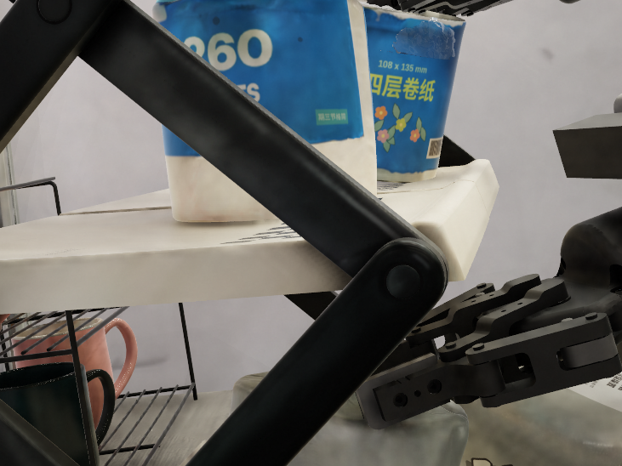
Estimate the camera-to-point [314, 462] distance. Estimated at 49.3 cm.
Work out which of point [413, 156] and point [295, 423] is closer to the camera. Point [295, 423].
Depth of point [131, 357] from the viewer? Its depth is about 107.7 cm.
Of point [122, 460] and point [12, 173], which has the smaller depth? Point [122, 460] is closer.
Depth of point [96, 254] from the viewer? 42.2 cm, roughly.
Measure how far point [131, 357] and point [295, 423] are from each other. They're about 71.7 cm apart.
